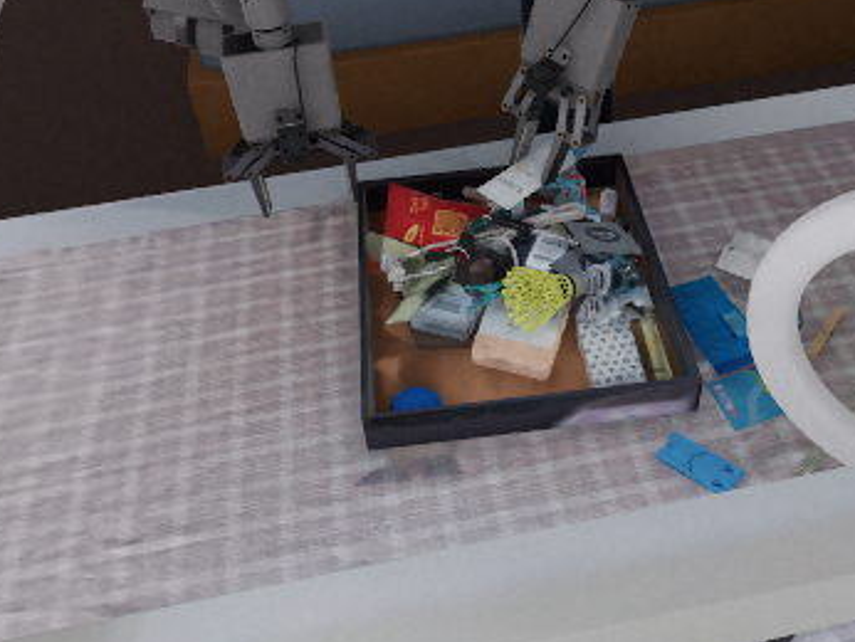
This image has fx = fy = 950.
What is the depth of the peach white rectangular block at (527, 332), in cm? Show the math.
Actual size ≈ 8.2 cm
Edges: (482, 322), (560, 340)
Size in the image = √((560 - 482)² + (340 - 322)²) = 80 px
Distance = focal length × actual size / size in the image = 950 × 8.2 / 80 = 97.4 cm
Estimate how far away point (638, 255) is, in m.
1.055
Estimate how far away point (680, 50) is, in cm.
252.5
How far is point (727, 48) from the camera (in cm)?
255.0
